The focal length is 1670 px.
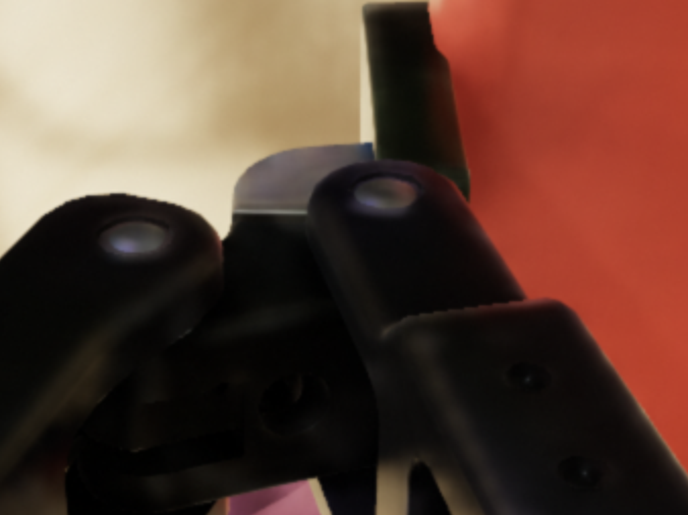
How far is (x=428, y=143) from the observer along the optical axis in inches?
5.39

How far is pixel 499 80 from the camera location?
0.150 meters

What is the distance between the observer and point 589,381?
0.097 m

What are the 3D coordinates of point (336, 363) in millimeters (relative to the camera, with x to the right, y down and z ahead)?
(-1, 8, 124)

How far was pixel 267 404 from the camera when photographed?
0.413ft

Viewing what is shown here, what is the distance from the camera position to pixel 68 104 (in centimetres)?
32.4

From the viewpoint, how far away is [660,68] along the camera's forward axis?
0.490 feet

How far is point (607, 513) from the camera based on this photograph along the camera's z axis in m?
0.087

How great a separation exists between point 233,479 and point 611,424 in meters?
0.041

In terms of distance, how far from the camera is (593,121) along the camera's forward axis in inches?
6.04

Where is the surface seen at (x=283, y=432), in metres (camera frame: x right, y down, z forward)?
(-0.005, 0.013, 0.126)

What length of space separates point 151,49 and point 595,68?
0.594ft

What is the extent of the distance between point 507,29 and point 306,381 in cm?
3.8

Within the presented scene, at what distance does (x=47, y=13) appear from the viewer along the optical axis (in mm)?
316

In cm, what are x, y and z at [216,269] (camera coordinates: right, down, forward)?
(-0.9, 0.1, 11.8)
